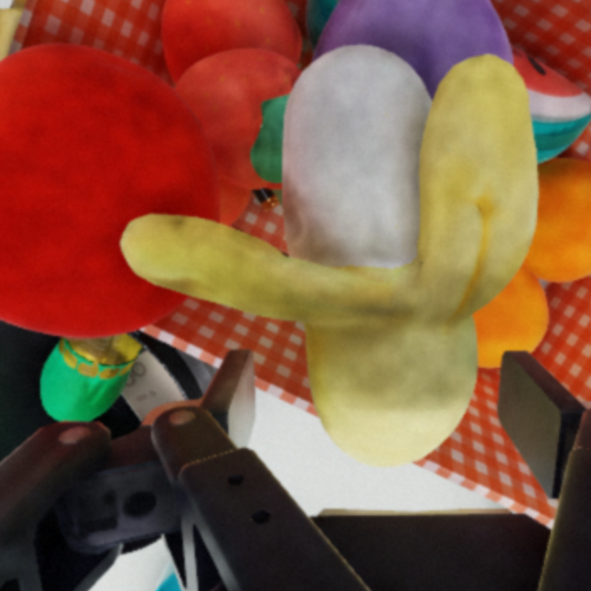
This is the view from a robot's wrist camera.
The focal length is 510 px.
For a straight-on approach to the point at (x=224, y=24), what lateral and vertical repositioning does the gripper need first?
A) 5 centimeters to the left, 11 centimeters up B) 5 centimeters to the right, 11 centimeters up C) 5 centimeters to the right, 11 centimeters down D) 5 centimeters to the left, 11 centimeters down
A
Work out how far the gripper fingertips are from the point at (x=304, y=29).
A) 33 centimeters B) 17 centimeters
B
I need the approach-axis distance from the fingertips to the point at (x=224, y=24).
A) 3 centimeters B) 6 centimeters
B
